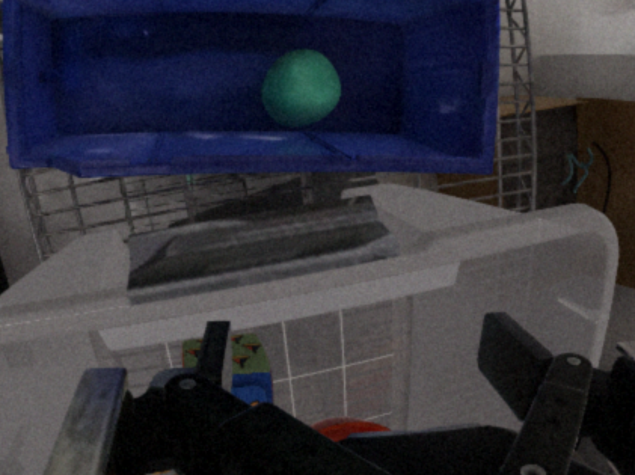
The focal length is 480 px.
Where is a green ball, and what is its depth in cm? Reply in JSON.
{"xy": [299, 97], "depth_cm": 35.7}
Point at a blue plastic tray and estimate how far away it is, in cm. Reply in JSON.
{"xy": [414, 103], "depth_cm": 40.4}
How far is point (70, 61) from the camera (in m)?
0.378
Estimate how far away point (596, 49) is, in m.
1.158
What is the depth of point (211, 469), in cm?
11.0
